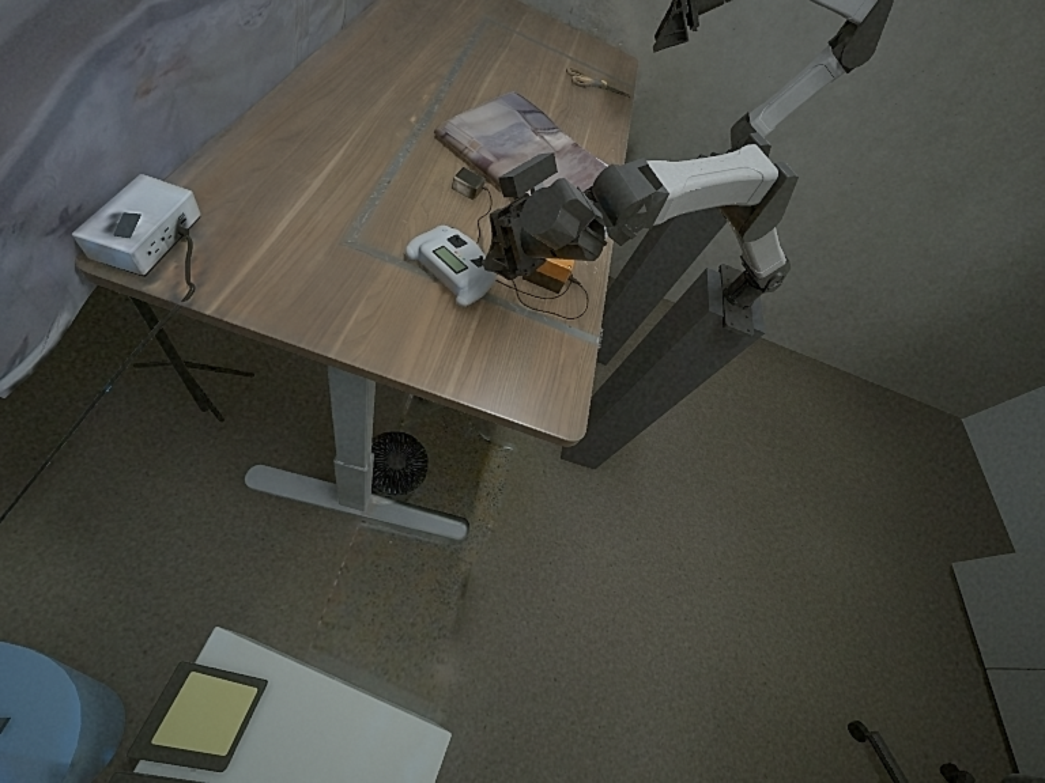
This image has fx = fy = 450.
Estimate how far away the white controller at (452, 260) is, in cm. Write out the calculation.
True size ~ 14.8 cm
Edges: (423, 233), (486, 292)
Apparent size = sqrt((486 - 423)**2 + (292 - 233)**2) = 86 px
Depth = focal length * true size / apparent size = 450 * 14.8 / 86 = 77.4 cm
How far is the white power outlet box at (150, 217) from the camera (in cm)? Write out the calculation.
True size ~ 14.8 cm
Edges: (100, 262), (183, 189)
Apparent size = sqrt((183 - 100)**2 + (262 - 189)**2) = 111 px
Depth = focal length * true size / apparent size = 450 * 14.8 / 111 = 60.0 cm
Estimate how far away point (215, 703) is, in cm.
85.3
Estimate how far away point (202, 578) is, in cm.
117.7
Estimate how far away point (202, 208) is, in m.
0.70
